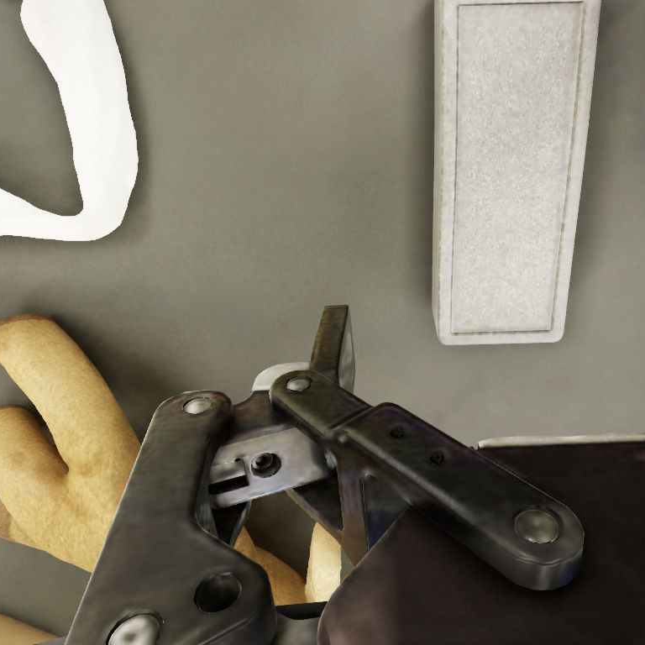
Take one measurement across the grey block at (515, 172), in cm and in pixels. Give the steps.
True size ≈ 5.2 cm
Endpoints: (434, 171), (582, 173)
Apparent size = √((582 - 434)² + (173 - 171)²) = 148 px
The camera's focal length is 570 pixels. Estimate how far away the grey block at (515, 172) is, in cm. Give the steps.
Distance from the camera = focal length × true size / apparent size = 570 × 5.2 / 148 = 20.0 cm
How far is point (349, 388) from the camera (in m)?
0.144
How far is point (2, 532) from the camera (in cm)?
27.0
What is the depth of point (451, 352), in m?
0.263
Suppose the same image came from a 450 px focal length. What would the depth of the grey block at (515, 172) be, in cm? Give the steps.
Distance from the camera = focal length × true size / apparent size = 450 × 5.2 / 148 = 15.8 cm
